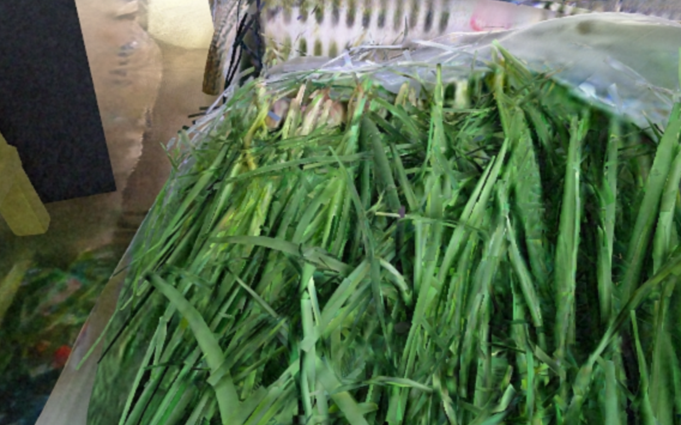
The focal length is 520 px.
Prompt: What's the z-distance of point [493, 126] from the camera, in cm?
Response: Roughly 31.2 centimetres

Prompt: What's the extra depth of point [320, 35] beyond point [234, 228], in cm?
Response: Roughly 10.0 centimetres

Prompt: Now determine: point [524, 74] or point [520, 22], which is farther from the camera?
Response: Point [520, 22]

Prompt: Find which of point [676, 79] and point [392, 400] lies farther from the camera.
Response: Point [676, 79]

